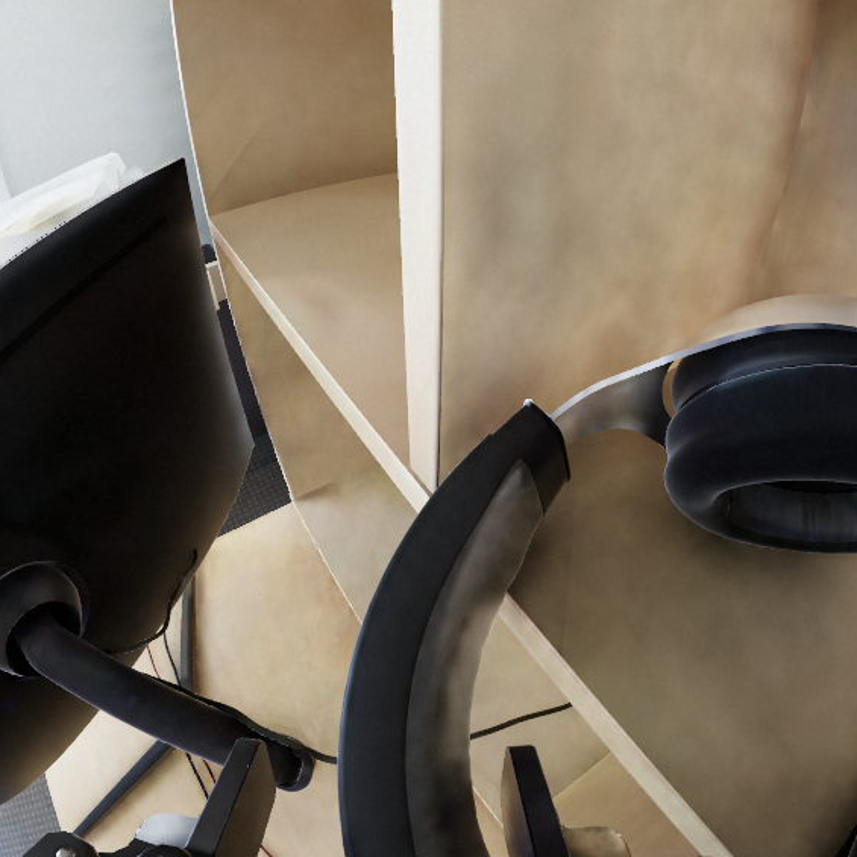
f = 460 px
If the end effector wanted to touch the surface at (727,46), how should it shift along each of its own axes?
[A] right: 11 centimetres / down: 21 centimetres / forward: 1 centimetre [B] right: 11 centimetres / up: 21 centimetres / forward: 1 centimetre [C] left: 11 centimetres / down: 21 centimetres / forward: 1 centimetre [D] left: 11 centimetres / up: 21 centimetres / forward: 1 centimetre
B

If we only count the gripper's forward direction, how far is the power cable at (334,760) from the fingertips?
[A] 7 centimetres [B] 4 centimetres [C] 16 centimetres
C

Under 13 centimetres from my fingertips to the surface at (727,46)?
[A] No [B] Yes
A

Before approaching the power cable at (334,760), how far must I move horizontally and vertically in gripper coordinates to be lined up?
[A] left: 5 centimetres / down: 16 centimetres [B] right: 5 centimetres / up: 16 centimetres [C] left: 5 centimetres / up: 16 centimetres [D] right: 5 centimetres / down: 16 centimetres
A

